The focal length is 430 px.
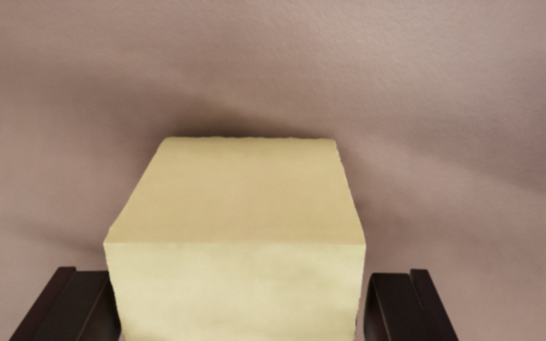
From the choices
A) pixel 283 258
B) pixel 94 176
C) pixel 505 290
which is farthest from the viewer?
pixel 505 290

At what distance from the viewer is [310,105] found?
0.465ft

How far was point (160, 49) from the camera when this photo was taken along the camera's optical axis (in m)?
0.133

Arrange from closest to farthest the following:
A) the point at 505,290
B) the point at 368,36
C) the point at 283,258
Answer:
the point at 283,258, the point at 368,36, the point at 505,290

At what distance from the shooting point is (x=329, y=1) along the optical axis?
0.127 metres

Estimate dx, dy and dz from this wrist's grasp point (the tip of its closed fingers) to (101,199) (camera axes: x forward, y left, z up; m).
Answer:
(0.030, 0.056, 0.020)

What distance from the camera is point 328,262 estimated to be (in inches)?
3.81

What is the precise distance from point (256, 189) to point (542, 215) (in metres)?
0.117

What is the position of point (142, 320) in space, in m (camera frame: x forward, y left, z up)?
(0.106, 0.033, -0.037)

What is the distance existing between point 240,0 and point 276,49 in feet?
0.059

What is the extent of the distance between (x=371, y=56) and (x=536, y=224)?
0.311 ft

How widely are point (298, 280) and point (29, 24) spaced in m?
0.111

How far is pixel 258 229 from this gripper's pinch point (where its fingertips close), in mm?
35

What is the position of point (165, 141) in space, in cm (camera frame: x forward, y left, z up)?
(14.3, 3.6, 1.0)

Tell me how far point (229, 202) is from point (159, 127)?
5.1 cm

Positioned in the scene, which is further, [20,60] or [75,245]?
[75,245]

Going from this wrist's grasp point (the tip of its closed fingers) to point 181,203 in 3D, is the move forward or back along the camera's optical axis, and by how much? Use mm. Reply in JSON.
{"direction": "back", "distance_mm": 21}

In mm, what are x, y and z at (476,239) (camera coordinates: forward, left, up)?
(167, -80, -27)

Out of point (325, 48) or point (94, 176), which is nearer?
point (325, 48)

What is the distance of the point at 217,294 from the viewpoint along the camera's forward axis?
10.2 centimetres

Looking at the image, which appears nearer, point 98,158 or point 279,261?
point 279,261

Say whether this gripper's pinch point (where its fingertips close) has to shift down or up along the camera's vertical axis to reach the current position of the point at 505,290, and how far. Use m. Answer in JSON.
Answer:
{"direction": "down", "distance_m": 0.020}

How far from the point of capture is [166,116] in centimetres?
14.4

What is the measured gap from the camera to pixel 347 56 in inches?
5.29

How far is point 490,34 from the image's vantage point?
0.131 metres

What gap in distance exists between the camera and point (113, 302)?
0.110 metres

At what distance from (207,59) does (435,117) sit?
0.255 ft
